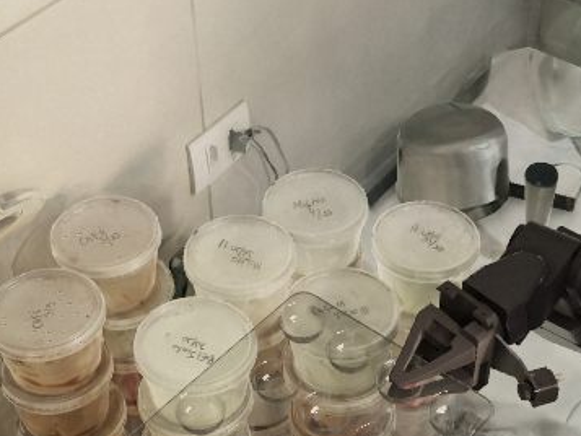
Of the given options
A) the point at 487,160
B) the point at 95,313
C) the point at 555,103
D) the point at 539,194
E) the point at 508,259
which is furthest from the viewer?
the point at 555,103

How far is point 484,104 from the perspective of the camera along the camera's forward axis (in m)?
2.170

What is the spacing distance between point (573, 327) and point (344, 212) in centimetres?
28.3

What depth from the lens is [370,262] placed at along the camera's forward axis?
6.171ft

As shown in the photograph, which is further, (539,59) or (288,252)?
(539,59)

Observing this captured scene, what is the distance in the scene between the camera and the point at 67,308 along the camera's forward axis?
1285mm

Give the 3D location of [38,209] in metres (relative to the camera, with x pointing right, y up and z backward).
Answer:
(-0.272, 0.009, -1.365)

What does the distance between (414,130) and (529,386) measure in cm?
86.3

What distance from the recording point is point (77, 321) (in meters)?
1.270

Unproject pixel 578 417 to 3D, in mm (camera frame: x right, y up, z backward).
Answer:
(388, -269, -1668)

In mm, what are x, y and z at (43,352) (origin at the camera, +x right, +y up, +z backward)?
(-244, -132, -1238)

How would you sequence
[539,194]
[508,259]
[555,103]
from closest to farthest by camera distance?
[508,259], [539,194], [555,103]

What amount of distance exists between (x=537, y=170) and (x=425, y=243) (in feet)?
1.330

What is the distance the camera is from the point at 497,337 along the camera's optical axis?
114.8 cm

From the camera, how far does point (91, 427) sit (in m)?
1.343

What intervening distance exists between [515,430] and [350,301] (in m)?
0.459

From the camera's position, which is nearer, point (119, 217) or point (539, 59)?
point (119, 217)

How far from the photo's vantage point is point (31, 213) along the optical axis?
135.9 centimetres

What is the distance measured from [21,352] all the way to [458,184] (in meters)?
0.845

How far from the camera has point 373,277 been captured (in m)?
1.302

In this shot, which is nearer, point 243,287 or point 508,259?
point 508,259

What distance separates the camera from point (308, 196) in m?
1.423

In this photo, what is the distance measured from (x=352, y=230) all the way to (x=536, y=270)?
0.258m
